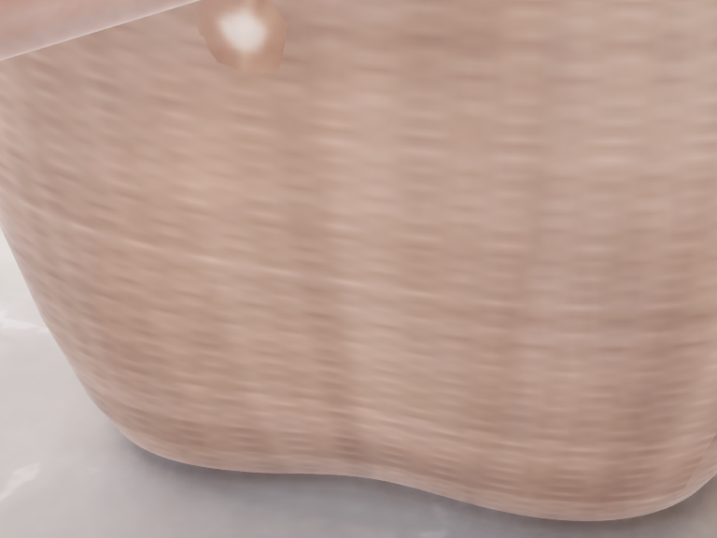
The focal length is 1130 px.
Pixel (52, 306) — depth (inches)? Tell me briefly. Pixel (52, 306) is at a depth of 28.7 inches.
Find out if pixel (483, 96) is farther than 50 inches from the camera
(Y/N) N
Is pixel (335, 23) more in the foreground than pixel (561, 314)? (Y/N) Y
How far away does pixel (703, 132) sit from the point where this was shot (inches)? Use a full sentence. From the viewpoint of this photo, pixel (703, 132) is 20.4 inches away.
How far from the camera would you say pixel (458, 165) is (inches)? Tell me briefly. Pixel (458, 165) sits 20.7 inches from the camera.
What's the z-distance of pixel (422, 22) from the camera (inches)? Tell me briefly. The picture puts pixel (422, 22) at a depth of 19.2 inches.
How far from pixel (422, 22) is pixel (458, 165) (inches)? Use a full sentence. The segment joining pixel (458, 165) and pixel (422, 22) has a length of 2.8 inches.
